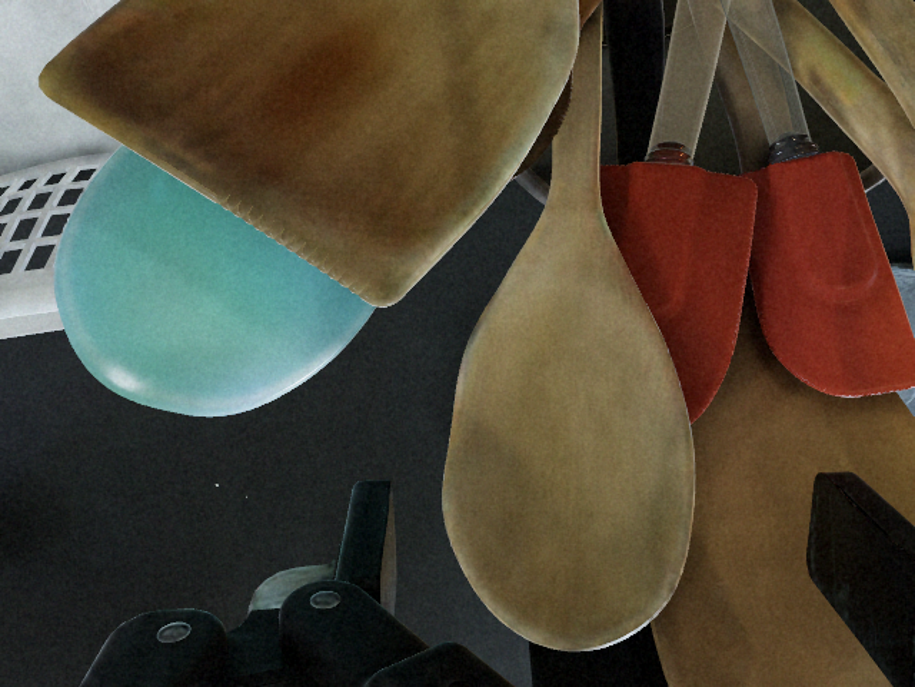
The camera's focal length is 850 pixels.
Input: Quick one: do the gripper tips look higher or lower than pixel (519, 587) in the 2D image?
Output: In the 2D image, the gripper tips appear higher than pixel (519, 587).
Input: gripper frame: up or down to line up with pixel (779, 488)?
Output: The gripper should go down.
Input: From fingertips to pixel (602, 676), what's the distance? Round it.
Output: 5 centimeters in a straight line.
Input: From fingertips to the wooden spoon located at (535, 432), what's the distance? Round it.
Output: 4 centimeters in a straight line.
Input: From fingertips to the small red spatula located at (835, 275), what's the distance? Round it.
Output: 10 centimeters in a straight line.
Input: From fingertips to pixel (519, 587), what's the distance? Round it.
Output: 3 centimeters in a straight line.
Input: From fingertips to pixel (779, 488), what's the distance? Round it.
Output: 7 centimeters in a straight line.
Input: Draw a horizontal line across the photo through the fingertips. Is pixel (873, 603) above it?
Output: No.
